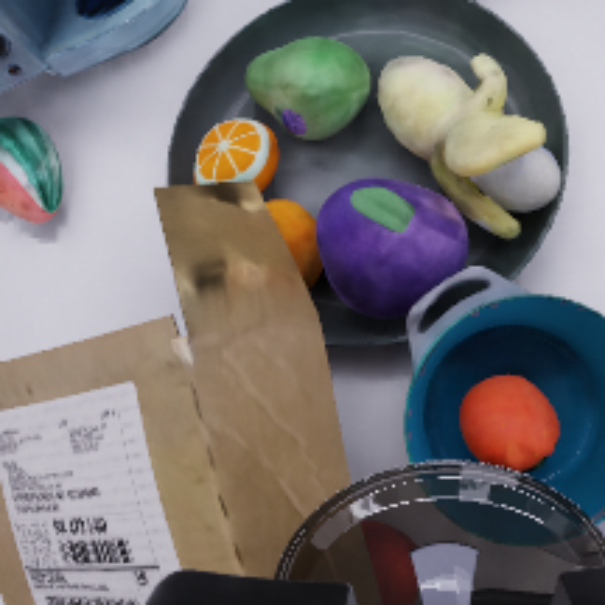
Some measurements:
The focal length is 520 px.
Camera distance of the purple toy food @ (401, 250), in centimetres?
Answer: 24.0 cm
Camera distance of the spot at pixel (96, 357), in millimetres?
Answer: 223 mm
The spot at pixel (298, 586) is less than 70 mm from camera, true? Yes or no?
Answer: yes
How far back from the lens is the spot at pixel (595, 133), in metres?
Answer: 0.289 m
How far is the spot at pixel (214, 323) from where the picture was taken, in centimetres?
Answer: 21.6 cm
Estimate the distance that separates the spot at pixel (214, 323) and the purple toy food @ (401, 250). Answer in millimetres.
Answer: 93 mm
